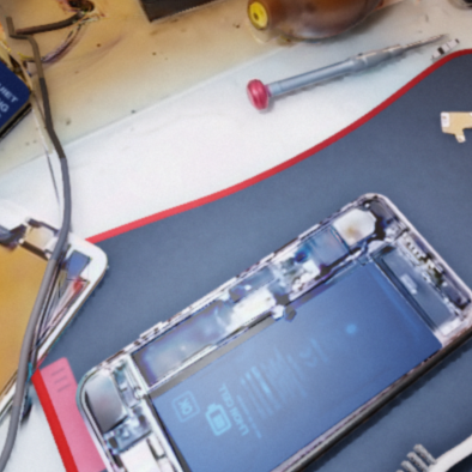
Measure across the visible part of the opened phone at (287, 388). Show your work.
True size ≈ 7.8 cm
Edges: (217, 288), (330, 450)
Size in pixels = √((330 − 217)² + (450 − 288)²) = 198 px
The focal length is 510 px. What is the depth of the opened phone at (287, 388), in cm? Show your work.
Depth = focal length × true size / size in pixels = 510 × 7.8 / 198 = 20.1 cm
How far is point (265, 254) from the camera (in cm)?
22.9
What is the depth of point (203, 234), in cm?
23.3
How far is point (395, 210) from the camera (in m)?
0.232
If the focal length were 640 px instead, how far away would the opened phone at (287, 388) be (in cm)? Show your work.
Depth = focal length × true size / size in pixels = 640 × 7.8 / 198 = 25.2 cm
